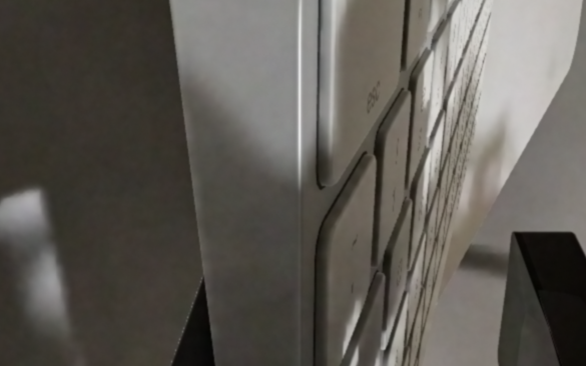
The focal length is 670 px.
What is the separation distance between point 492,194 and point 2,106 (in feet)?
1.157

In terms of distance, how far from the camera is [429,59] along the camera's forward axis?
0.087 meters

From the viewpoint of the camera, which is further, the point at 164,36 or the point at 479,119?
the point at 479,119

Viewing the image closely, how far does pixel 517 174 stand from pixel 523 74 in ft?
1.767

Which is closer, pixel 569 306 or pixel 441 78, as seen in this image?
pixel 569 306

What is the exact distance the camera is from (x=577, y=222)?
3.028 feet

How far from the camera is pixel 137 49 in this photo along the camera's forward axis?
11.6 centimetres

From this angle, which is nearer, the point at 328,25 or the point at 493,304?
the point at 328,25

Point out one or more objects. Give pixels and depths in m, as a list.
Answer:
- white keyboard (365, 70): 0.049 m

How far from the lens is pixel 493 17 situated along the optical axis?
33.1 cm

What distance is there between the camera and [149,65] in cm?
12.0

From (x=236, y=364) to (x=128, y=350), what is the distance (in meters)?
0.086

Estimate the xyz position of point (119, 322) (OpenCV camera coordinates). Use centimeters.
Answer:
(-3.1, 2.5, 12.5)

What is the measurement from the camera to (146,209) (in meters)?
0.126

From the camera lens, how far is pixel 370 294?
0.071m

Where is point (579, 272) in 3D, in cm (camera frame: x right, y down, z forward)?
(3.1, 1.0, 7.0)

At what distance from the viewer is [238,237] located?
44 mm
